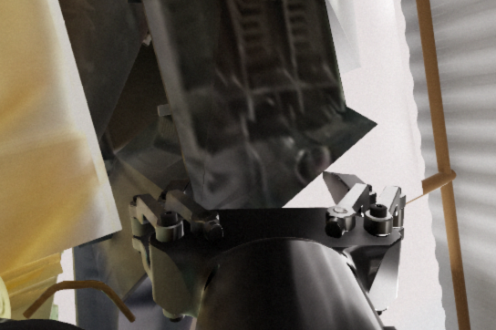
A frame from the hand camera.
Question: How far away along the pointing direction is point (333, 21) from the gripper fingertips?
A. 37 millimetres
B. 170 millimetres
C. 80 millimetres
D. 17 millimetres
Answer: C.

Question: Before approaching point (333, 21), how far must I move horizontally and vertically to be lined up?
A. 70 millimetres to the right, then 121 millimetres up
B. 70 millimetres to the left, then 121 millimetres down
C. 70 millimetres to the left, then 121 millimetres up
D. 70 millimetres to the right, then 121 millimetres down
Answer: A.

Question: How big is the sideways gap from the hand to point (20, 299), and which way?
A. 257 millimetres to the right
B. 257 millimetres to the left
Answer: B.

Question: On which side, left or right, of the fingers is point (162, 99)?
A. right
B. left
Answer: B.

Question: How far to go forward till I'm level with point (162, 99)?
A. 189 millimetres
B. 809 millimetres
C. 391 millimetres
Answer: C.

Question: what is distance of point (20, 299) to the camera
A. 345 millimetres
B. 781 millimetres
C. 1176 millimetres
D. 519 millimetres
Answer: A.

Question: Vertically, in the gripper's view, how far is point (20, 299) from the jaws' center line?
A. 168 millimetres down
B. 168 millimetres up
Answer: A.

